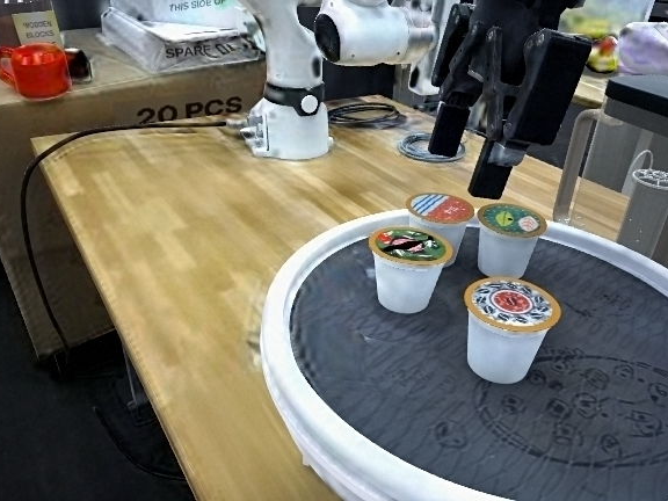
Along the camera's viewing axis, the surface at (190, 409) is 533 mm out.
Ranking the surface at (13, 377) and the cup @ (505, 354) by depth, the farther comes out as the surface at (13, 377).
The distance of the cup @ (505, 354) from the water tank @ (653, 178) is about 257 mm.
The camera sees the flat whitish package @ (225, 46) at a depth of 1454 mm.
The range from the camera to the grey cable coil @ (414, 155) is 1146 mm.
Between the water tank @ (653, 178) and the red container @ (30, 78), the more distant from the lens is the red container.
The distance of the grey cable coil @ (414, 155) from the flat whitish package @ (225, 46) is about 646 mm.
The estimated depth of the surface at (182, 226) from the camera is 854 mm.
